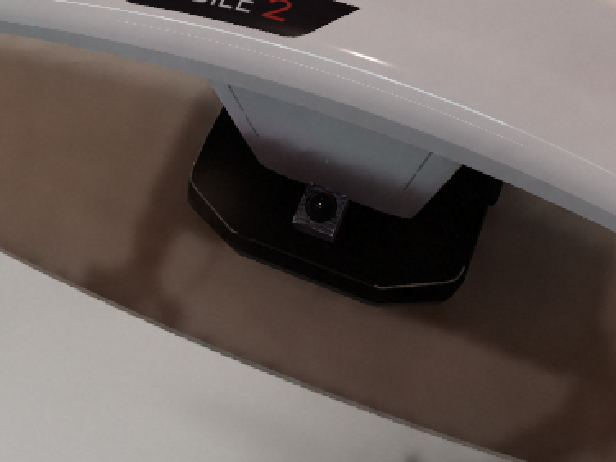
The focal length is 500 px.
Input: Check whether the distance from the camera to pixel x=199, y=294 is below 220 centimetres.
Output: yes
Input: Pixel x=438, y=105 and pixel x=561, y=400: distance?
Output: approximately 859 millimetres
